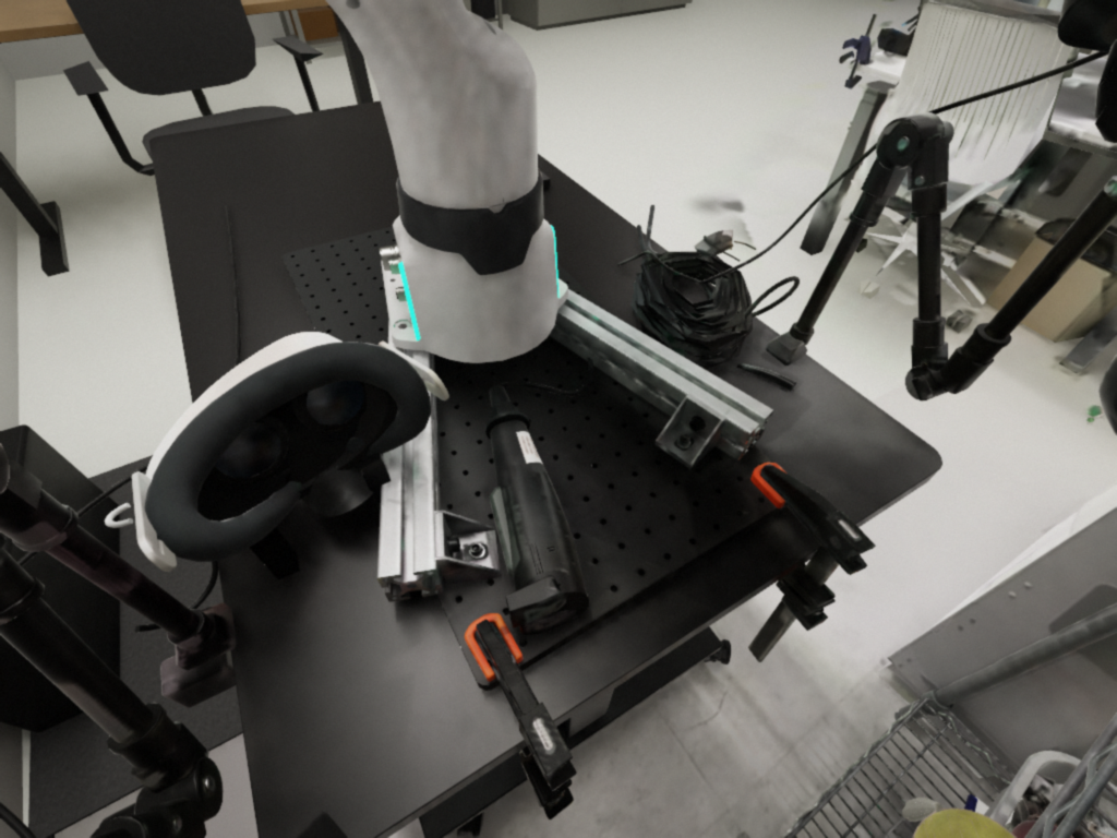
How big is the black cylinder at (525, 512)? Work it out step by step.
Actual size ≈ 17.2 cm
Edge pixels: (503, 422), (554, 628)
Size in pixels = √((554 − 503)² + (628 − 422)²) = 212 px
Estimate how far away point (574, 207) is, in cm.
80.7
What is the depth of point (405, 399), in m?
0.35
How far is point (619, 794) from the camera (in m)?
0.95
